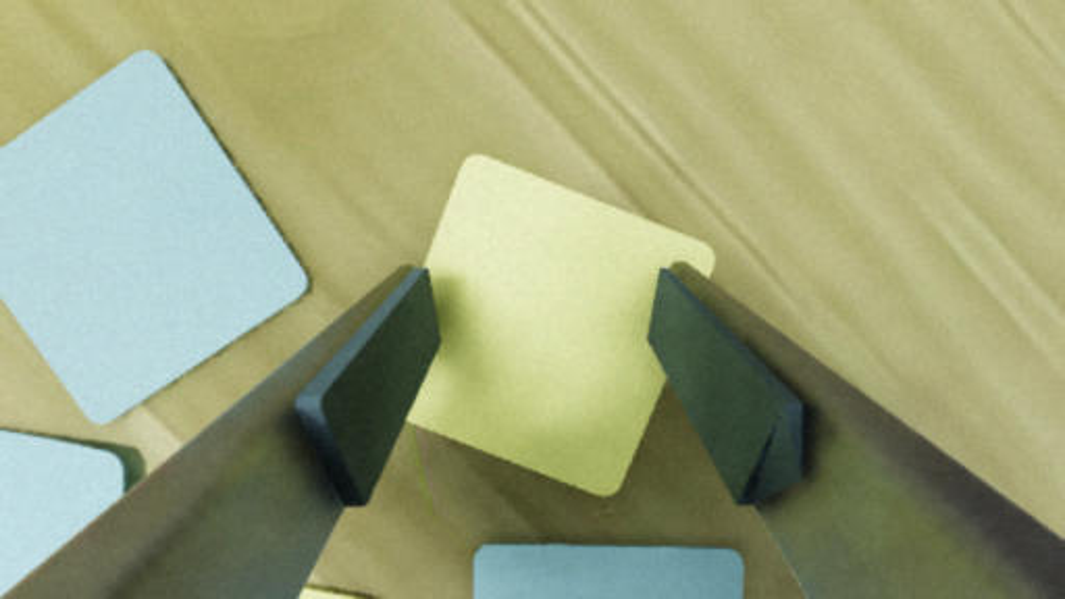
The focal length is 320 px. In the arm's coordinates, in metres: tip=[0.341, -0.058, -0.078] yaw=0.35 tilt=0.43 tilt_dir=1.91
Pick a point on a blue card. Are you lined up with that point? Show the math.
Blue card: at (84, 242)
Spot straight below the gripper: (542, 303)
Offset right in the picture ~ -0.129 m
Offset up in the picture ~ 0.018 m
Picture right, in the arm's axes = (cos(yaw), sin(yaw)) = (cos(0.35), sin(0.35)) = (0.939, 0.343)
Picture up, in the arm's axes = (-sin(yaw), cos(yaw)) = (-0.343, 0.939)
Move = offset right * picture right + offset up * picture up = -0.129 * (0.939, 0.343) + 0.018 * (-0.343, 0.939) = (-0.127, -0.027) m
New position = tip + move = (0.341, -0.058) + (-0.127, -0.027) = (0.214, -0.085) m
Length of the move = sqrt((-0.127)**2 + (-0.027)**2) = 0.130 m
Lined up (within 0.02 m)? 0.130 >= 0.02, so no
